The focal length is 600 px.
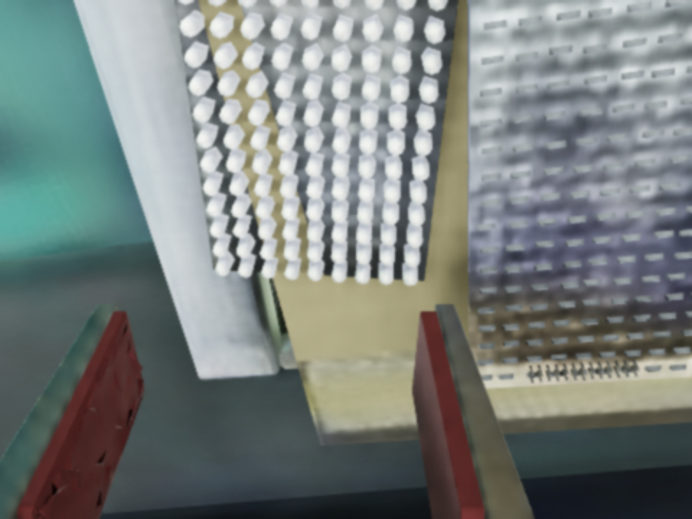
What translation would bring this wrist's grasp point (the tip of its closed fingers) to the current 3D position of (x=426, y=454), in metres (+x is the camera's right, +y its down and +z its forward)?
(0.027, 0.016, -0.012)

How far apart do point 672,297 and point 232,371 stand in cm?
15.3

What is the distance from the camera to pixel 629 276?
16.4 centimetres

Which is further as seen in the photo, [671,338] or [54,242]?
[54,242]

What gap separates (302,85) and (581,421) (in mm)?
169

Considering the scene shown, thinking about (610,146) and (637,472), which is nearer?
(610,146)

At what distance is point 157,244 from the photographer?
19.8 cm

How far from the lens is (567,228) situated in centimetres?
15.5

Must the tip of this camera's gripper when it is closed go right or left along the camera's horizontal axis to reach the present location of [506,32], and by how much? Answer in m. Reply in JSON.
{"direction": "right", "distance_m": 0.047}

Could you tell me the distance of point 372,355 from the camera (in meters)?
0.212

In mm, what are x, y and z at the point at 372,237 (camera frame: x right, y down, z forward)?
(8, -7, 181)

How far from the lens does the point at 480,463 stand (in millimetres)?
82

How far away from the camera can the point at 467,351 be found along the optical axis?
102 mm

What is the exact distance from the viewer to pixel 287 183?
165mm

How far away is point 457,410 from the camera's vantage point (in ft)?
0.300

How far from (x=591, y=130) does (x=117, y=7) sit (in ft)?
0.404

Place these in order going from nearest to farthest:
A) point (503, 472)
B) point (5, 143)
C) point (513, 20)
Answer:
1. point (503, 472)
2. point (513, 20)
3. point (5, 143)

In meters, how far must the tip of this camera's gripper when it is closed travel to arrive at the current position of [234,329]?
0.107

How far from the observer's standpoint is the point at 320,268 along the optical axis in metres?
0.183

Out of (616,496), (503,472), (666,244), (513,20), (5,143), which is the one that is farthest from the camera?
(616,496)

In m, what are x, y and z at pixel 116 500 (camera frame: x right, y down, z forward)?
(-0.132, 0.138, 0.338)

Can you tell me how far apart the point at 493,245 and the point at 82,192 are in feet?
0.471

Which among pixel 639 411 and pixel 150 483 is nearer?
pixel 639 411

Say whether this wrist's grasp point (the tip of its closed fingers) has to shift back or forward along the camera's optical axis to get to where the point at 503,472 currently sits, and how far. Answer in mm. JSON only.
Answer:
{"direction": "back", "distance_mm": 36}

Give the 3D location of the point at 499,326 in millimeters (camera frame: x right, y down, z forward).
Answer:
(45, 20, 177)

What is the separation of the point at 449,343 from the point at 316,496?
0.264 metres

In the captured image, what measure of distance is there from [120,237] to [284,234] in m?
0.082
